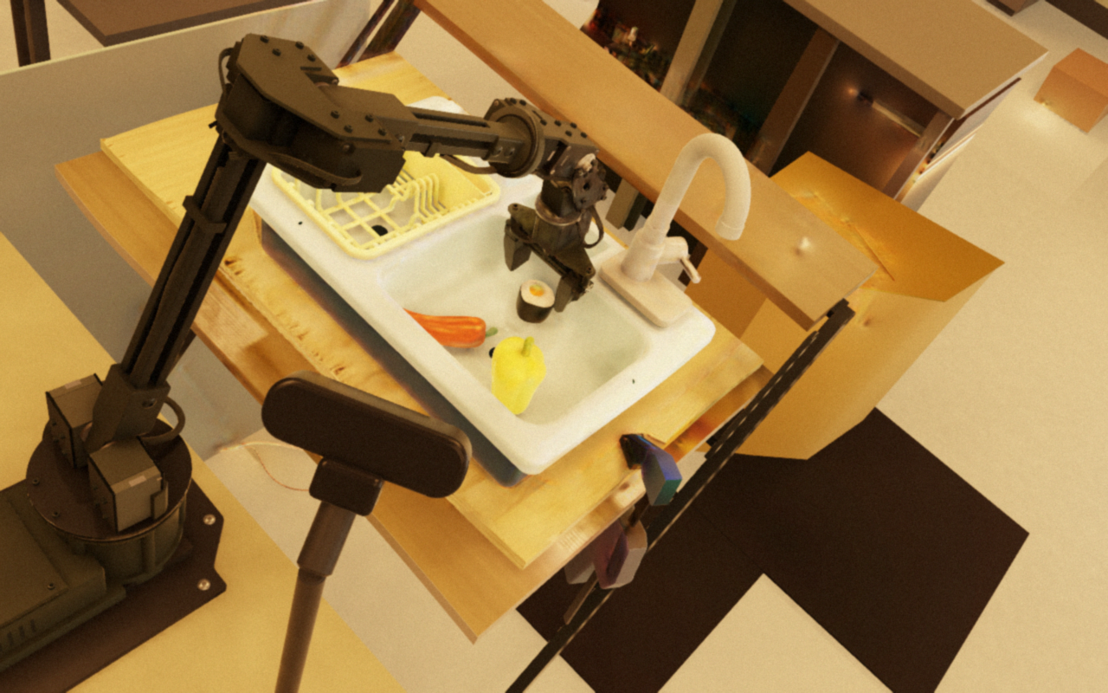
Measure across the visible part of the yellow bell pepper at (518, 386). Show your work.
True span ~ 6.9 cm
Opposite edges: (518, 337), (518, 414)
Span in the image = 414 - 337 = 77 px
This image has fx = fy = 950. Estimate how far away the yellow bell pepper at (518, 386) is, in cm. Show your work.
Distance = focal length * true span / span in the image = 950 * 6.9 / 77 = 85.1 cm
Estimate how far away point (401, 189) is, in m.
0.931
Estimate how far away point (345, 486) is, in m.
0.394
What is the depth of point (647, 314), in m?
0.861
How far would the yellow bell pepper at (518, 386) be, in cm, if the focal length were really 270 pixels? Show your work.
Distance = focal length * true span / span in the image = 270 * 6.9 / 77 = 24.2 cm
